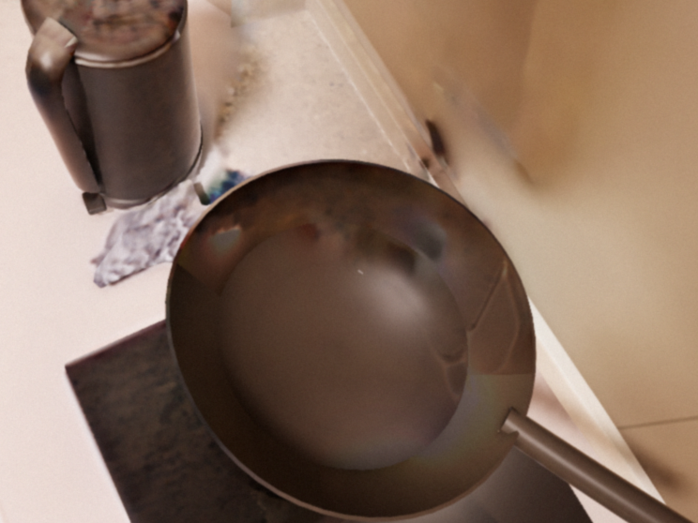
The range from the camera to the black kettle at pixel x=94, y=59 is 42cm.
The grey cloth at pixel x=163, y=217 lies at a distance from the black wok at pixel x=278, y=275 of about 16cm.
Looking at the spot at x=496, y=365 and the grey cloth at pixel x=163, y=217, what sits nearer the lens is the spot at x=496, y=365.
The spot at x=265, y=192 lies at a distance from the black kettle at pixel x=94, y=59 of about 17cm.
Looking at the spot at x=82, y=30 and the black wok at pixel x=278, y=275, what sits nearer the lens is the spot at x=82, y=30.
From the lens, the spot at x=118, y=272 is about 57cm away.
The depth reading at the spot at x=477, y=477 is 42cm.
